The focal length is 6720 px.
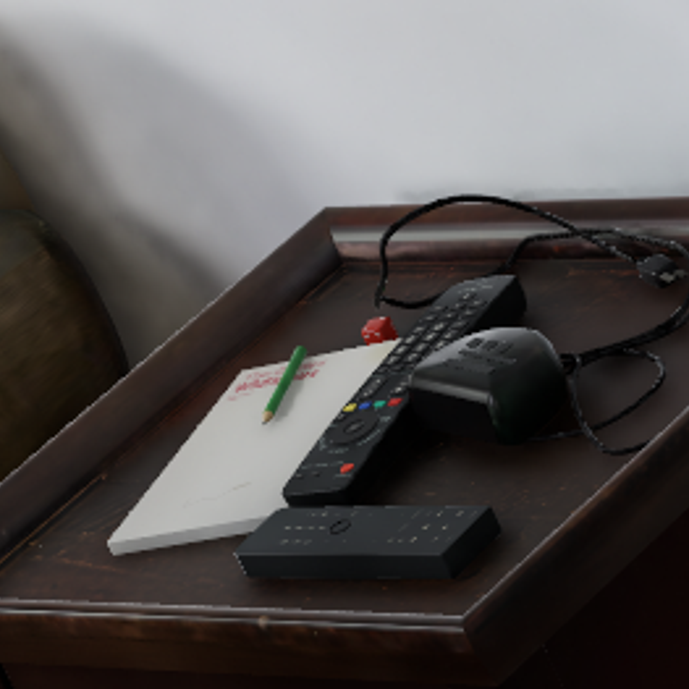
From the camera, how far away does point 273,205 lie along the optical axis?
4.169m

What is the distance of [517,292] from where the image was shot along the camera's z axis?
150.99 inches

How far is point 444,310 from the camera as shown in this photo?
3.834 m

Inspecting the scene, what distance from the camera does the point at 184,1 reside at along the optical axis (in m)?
4.109

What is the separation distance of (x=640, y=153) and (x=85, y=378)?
479 mm

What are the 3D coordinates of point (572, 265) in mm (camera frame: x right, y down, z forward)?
(132, -45, 3882)

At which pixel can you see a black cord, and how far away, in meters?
(656, 265), 3.794 meters

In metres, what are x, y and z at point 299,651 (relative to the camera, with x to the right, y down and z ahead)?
(-0.024, 0.162, 3.561)

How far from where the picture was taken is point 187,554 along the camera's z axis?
3.752m

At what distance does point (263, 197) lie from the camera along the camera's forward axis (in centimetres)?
417.2

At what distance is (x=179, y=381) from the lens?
395.3 cm

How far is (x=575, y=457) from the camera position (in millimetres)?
3642

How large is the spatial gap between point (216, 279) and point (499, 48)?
0.385 meters
